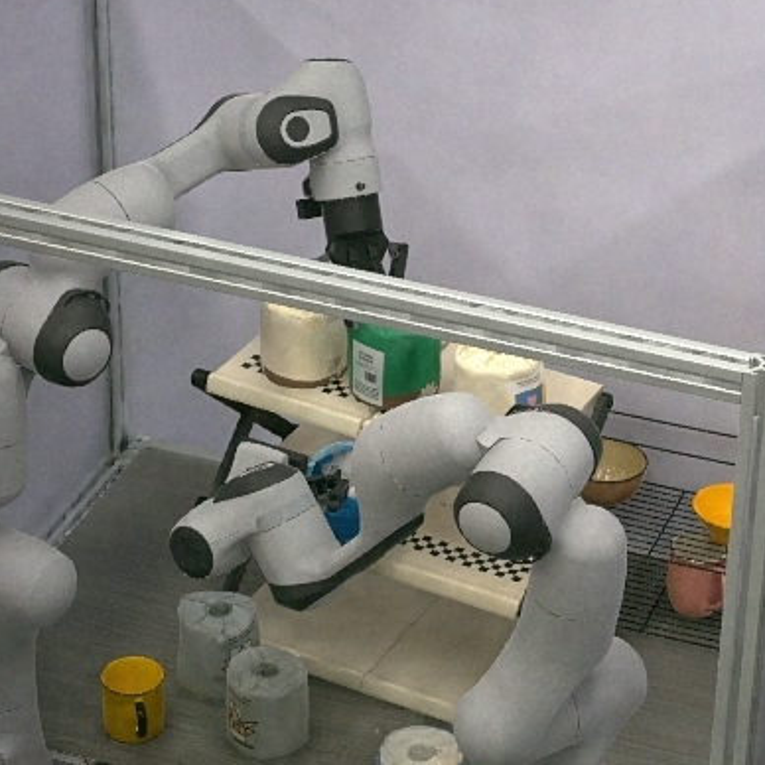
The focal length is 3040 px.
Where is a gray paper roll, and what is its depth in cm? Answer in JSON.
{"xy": [261, 683], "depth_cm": 398.9}
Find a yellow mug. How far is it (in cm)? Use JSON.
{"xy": [129, 708], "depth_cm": 401.8}
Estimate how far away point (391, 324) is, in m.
3.141
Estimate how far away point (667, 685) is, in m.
4.222
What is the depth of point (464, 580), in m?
4.012
